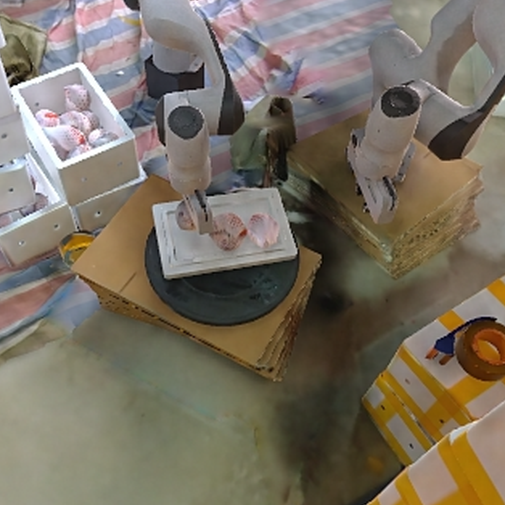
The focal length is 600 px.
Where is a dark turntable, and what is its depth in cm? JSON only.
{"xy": [211, 299], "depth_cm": 143.3}
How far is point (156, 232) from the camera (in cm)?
150.6
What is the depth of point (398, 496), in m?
0.780
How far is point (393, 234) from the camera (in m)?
1.616
